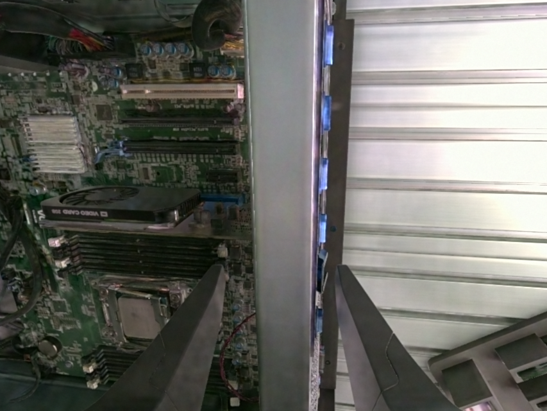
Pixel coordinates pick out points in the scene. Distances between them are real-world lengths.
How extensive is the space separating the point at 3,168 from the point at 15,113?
2.05 inches

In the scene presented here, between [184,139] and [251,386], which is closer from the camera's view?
[184,139]

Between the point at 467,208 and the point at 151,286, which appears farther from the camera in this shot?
the point at 151,286

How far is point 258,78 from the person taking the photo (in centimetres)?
7.9

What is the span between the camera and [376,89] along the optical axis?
230 mm

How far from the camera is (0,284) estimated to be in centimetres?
34.1

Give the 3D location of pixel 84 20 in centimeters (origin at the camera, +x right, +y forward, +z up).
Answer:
(-12.1, 21.0, 12.0)

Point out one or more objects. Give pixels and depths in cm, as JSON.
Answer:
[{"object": "expansion card", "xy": [89, 203], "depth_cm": 21.4}]

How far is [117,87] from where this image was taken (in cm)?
23.5

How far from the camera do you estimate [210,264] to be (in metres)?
0.269

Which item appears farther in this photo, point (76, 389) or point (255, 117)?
point (76, 389)

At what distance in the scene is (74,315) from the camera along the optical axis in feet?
1.060

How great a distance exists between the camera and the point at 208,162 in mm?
248

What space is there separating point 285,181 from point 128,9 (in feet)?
0.572

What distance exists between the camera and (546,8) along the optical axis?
8.06 inches

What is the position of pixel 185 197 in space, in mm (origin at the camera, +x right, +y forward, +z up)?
(-60, 217, 6)

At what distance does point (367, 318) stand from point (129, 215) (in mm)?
153

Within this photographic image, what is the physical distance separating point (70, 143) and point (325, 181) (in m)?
0.240
